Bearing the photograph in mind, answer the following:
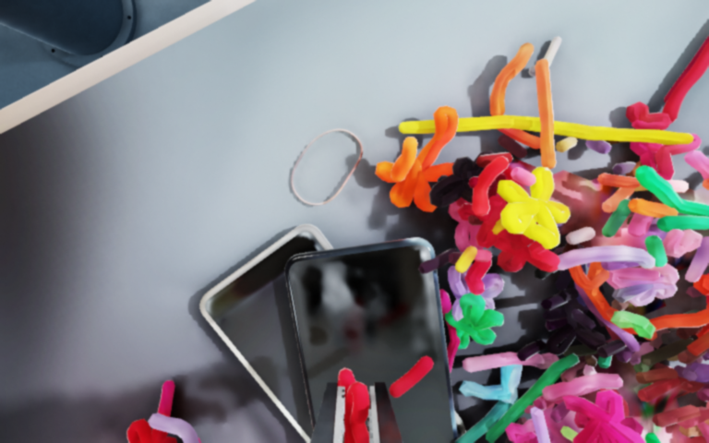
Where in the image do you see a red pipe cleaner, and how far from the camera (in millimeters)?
(669, 107), 198 millimeters

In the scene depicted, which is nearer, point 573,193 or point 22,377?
point 573,193

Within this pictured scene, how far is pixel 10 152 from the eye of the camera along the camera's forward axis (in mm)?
208

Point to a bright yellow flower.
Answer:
(546, 234)

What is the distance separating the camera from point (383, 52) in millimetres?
202

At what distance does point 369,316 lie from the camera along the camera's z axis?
0.658 ft

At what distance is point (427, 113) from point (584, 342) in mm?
158

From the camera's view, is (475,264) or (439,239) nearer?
(475,264)

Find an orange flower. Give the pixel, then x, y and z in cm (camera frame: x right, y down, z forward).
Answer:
[415,176], at (3.3, -2.4, 19.7)

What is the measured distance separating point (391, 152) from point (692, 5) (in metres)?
0.180

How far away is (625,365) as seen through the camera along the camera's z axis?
8.66 inches

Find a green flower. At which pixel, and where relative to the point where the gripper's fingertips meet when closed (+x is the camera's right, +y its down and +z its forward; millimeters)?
(479, 326), offset (69, -24, 46)

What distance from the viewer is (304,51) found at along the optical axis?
202 millimetres

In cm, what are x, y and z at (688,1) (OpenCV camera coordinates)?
(18.1, -11.9, 20.0)

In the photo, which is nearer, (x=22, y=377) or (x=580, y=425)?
(x=580, y=425)

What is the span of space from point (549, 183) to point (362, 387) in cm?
12.6

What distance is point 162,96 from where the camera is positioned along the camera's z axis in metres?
0.204

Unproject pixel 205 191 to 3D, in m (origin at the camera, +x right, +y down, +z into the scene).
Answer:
(-0.086, -0.017, 0.211)

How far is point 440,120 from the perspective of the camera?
0.620ft

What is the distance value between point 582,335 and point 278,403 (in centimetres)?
17.9

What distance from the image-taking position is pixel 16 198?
21.1 cm
